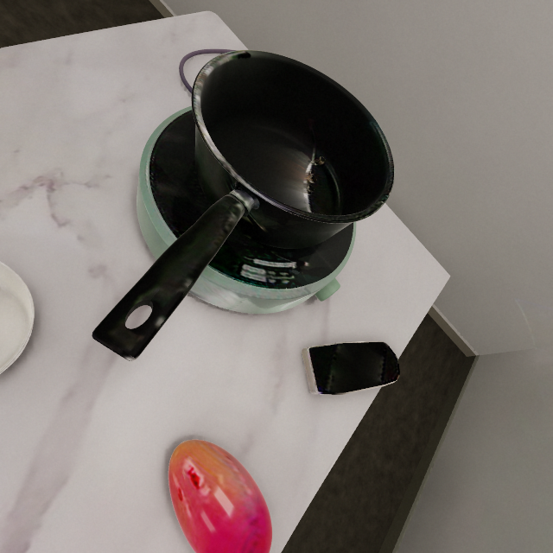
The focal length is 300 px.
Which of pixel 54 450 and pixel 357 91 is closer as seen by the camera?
pixel 54 450

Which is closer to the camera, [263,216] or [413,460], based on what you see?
[263,216]

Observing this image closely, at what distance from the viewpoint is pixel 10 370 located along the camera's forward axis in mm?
261

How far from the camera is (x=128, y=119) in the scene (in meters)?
0.39

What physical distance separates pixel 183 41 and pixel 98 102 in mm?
195

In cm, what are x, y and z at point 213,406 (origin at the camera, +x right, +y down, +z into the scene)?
(-6.5, 13.4, 31.3)

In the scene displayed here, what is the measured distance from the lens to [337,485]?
104.0 centimetres

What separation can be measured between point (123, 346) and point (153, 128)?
350 mm

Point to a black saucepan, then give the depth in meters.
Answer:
(317, 159), 0.401 meters

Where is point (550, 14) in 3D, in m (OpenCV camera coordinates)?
(0.661, -0.632, 0.731)

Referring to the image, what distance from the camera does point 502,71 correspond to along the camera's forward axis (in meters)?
0.84

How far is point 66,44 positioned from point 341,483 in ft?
4.29

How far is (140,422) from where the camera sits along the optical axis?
0.28 metres

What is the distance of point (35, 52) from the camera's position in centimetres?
37.5

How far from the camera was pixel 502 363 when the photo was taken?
131.0 cm

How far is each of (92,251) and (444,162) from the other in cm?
114.9

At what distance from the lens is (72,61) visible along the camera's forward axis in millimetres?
390

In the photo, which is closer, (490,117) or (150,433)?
(150,433)
